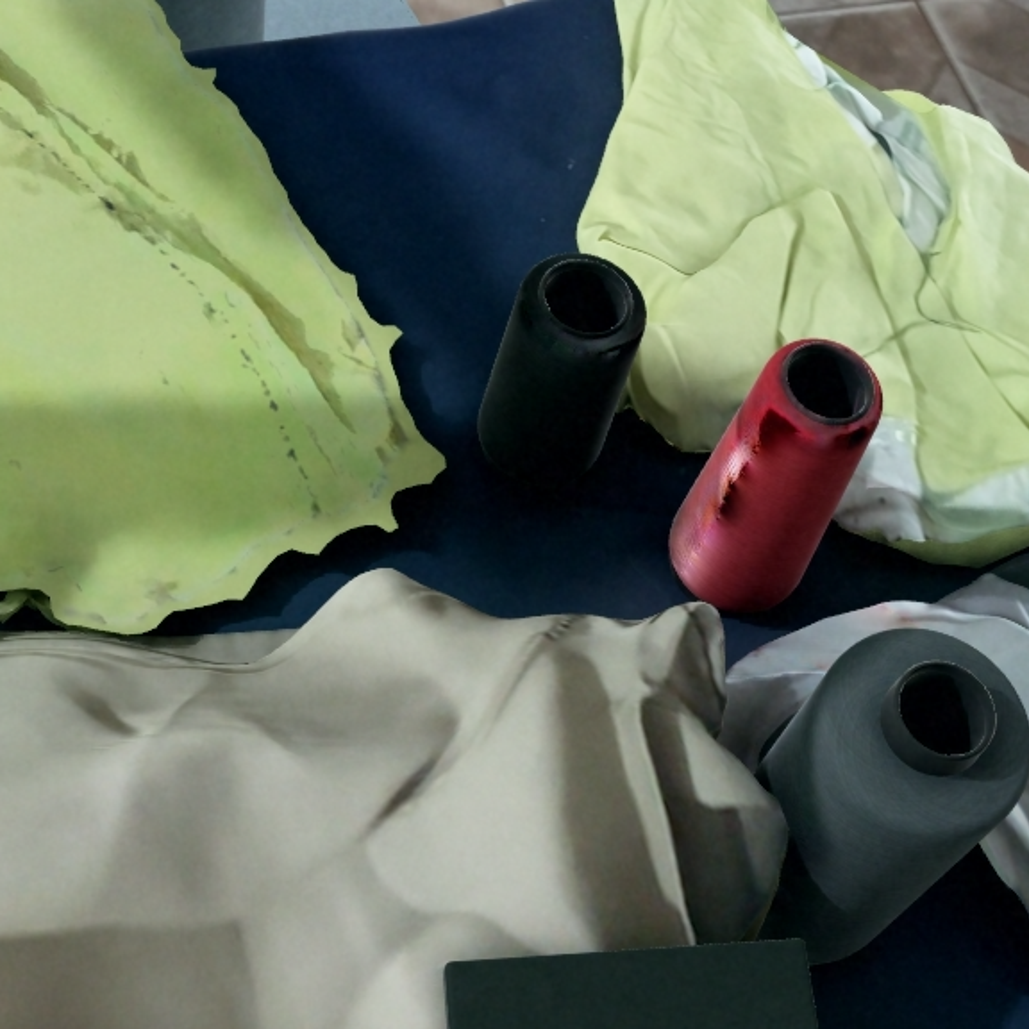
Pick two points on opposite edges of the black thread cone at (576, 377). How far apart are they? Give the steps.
Physical size ≈ 4.8 cm
Opposite edges: (498, 351), (621, 392)
Size in pixels = √((621 - 498)² + (392 - 351)²) = 130 px
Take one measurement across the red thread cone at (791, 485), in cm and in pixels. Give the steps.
Physical size ≈ 5.0 cm
Opposite edges: (716, 447), (835, 507)
Size in pixels = √((835 - 716)² + (507 - 447)²) = 133 px
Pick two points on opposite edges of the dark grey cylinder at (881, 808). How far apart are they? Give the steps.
Physical size ≈ 6.9 cm
Opposite edges: (793, 720), (944, 871)
Size in pixels = √((944 - 793)² + (871 - 720)²) = 214 px
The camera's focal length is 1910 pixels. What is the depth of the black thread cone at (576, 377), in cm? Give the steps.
Depth = focal length · physical size / size in pixels = 1910 · 4.8 / 130 = 70.5 cm
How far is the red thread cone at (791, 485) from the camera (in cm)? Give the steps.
Depth = focal length · physical size / size in pixels = 1910 · 5.0 / 133 = 71.8 cm
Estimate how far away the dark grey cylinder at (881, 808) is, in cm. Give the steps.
Depth = focal length · physical size / size in pixels = 1910 · 6.9 / 214 = 61.6 cm
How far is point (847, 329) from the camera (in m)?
0.84
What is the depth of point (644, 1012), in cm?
58.1
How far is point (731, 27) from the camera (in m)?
0.92
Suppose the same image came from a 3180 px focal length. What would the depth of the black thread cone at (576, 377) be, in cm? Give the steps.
Depth = focal length · physical size / size in pixels = 3180 · 4.8 / 130 = 117.4 cm
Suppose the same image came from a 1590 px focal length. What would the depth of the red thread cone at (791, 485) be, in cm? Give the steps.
Depth = focal length · physical size / size in pixels = 1590 · 5.0 / 133 = 59.8 cm
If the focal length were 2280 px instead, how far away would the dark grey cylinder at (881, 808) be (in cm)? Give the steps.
Depth = focal length · physical size / size in pixels = 2280 · 6.9 / 214 = 73.5 cm
